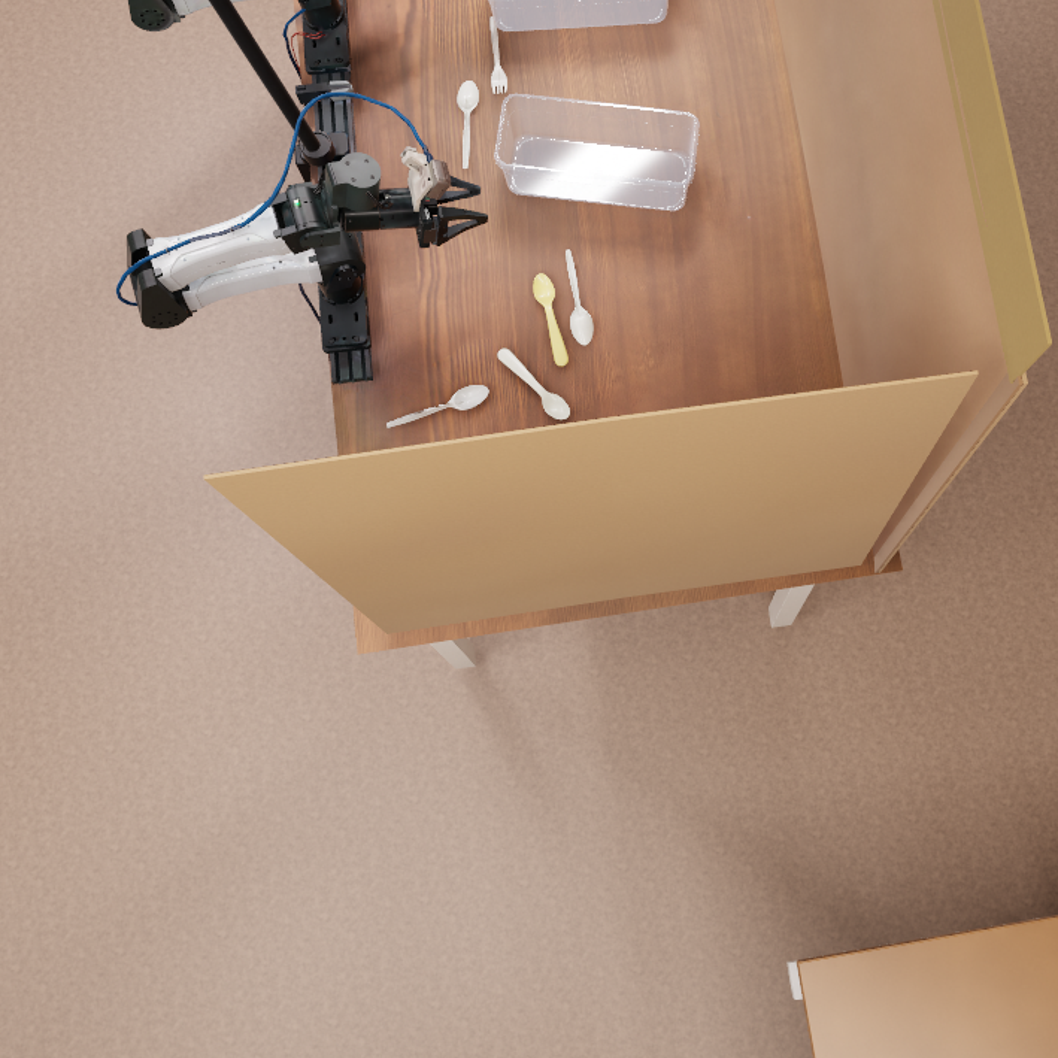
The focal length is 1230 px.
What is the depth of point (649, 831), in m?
2.498
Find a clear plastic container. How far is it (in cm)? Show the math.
Position in the image: (612, 172)
Edges: (496, 142), (695, 163)
Apparent size = √((695 - 496)² + (163 - 142)²) = 200 px
Physical size ≈ 32.9 cm
Distance = focal length · physical size / apparent size = 1230 · 32.9 / 200 = 202.3 cm
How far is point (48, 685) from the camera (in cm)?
254.0
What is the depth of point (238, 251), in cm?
170.9
